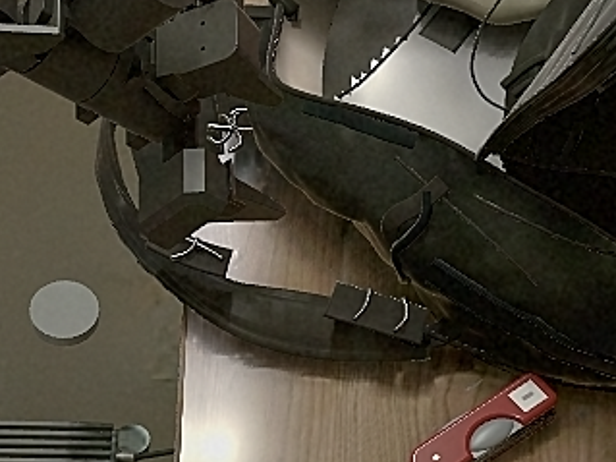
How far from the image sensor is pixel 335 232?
3808 mm

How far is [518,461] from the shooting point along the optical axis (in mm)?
3701

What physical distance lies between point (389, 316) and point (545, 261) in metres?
0.12

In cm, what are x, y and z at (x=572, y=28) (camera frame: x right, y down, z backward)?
(17.6, -13.5, -367.5)

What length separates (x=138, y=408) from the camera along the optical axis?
476.3 centimetres

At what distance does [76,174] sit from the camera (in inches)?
193.16

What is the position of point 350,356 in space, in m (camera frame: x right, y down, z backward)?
(0.029, 0.085, -3.728)

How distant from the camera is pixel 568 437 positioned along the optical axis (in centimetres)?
371.2

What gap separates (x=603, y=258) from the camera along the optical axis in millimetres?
3652

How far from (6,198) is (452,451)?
127.9 centimetres

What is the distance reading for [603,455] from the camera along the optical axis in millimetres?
3704

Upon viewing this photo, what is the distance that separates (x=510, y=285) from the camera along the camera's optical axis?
3687 mm
